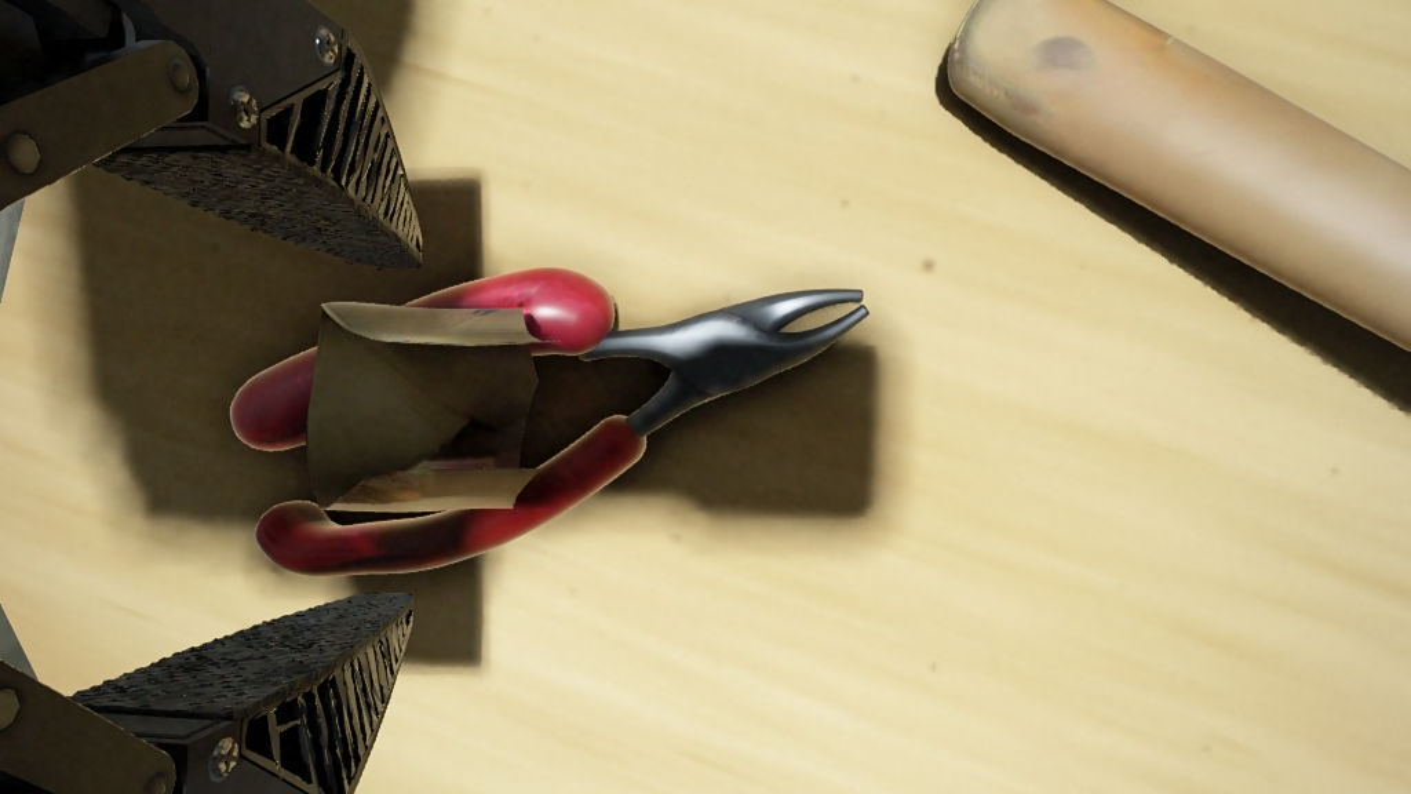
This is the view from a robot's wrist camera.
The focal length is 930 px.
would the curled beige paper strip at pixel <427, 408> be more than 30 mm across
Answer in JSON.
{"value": true}

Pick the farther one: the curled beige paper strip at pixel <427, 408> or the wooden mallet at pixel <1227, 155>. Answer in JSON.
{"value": "curled beige paper strip"}

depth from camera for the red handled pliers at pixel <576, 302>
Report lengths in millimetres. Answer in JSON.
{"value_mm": 212}

